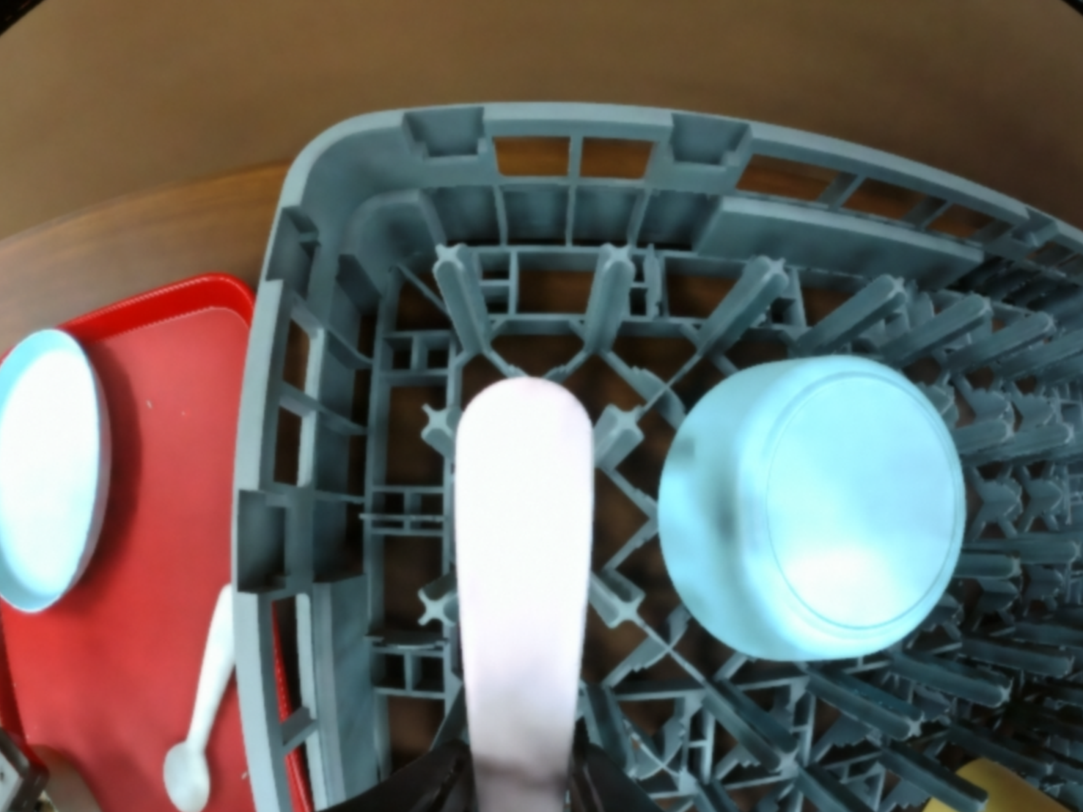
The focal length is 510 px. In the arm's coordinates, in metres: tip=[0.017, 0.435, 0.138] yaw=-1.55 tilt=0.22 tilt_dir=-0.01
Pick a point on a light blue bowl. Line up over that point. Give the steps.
Light blue bowl: pixel (824, 497)
Spot straight below the gripper: (537, 621)
Gap right in the picture ≈ 0.086 m
Gap up in the picture ≈ 0.051 m
Picture right, in the arm's axes = (cos(yaw), sin(yaw)) = (cos(-1.55), sin(-1.55)) = (0.021, -1.000)
Picture up, in the arm's axes = (-sin(yaw), cos(yaw)) = (1.000, 0.021)
Move = gap right * picture right + gap up * picture up = 0.086 * (0.021, -1.000) + 0.051 * (1.000, 0.021) = (0.053, -0.085) m
Target = tip + move = (0.017, 0.435) + (0.053, -0.085) = (0.070, 0.350) m
Length of the move = sqrt(0.053^2 + (-0.085)^2) = 0.100 m
Lined up to begin with (within 0.02 m)? 0.100 >= 0.02, so no
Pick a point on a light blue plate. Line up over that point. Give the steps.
Light blue plate: pixel (18, 534)
Spot straight below the gripper: (537, 621)
Gap right in the picture ≈ -0.367 m
Gap up in the picture ≈ 0.015 m
Picture right, in the arm's axes = (cos(yaw), sin(yaw)) = (cos(-1.55), sin(-1.55)) = (0.021, -1.000)
Picture up, in the arm's axes = (-sin(yaw), cos(yaw)) = (1.000, 0.021)
Move = gap right * picture right + gap up * picture up = -0.367 * (0.021, -1.000) + 0.015 * (1.000, 0.021) = (0.007, 0.367) m
Target = tip + move = (0.017, 0.435) + (0.007, 0.367) = (0.024, 0.802) m
Length of the move = sqrt(0.007^2 + 0.367^2) = 0.367 m
Lined up to begin with (within 0.02 m)? 0.367 >= 0.02, so no
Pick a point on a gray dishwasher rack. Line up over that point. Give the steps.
Gray dishwasher rack: pixel (385, 230)
Spot straight below the gripper: (537, 621)
Gap right in the picture ≈ -0.067 m
Gap up in the picture ≈ 0.170 m
Picture right, in the arm's axes = (cos(yaw), sin(yaw)) = (cos(-1.55), sin(-1.55)) = (0.021, -1.000)
Picture up, in the arm's axes = (-sin(yaw), cos(yaw)) = (1.000, 0.021)
Move = gap right * picture right + gap up * picture up = -0.067 * (0.021, -1.000) + 0.170 * (1.000, 0.021) = (0.169, 0.071) m
Target = tip + move = (0.017, 0.435) + (0.169, 0.071) = (0.186, 0.506) m
Length of the move = sqrt(0.169^2 + 0.071^2) = 0.183 m
Lined up to begin with (within 0.02 m)? 0.183 >= 0.02, so no
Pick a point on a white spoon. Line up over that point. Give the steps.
White spoon: pixel (179, 768)
Spot straight below the gripper: (537, 621)
Gap right in the picture ≈ -0.204 m
Gap up in the picture ≈ -0.108 m
Picture right, in the arm's axes = (cos(yaw), sin(yaw)) = (cos(-1.55), sin(-1.55)) = (0.021, -1.000)
Picture up, in the arm's axes = (-sin(yaw), cos(yaw)) = (1.000, 0.021)
Move = gap right * picture right + gap up * picture up = -0.204 * (0.021, -1.000) + (-0.108) * (1.000, 0.021) = (-0.112, 0.202) m
Target = tip + move = (0.017, 0.435) + (-0.112, 0.202) = (-0.095, 0.637) m
Length of the move = sqrt((-0.112)^2 + 0.202^2) = 0.231 m
Lined up to begin with (within 0.02 m)? 0.231 >= 0.02, so no
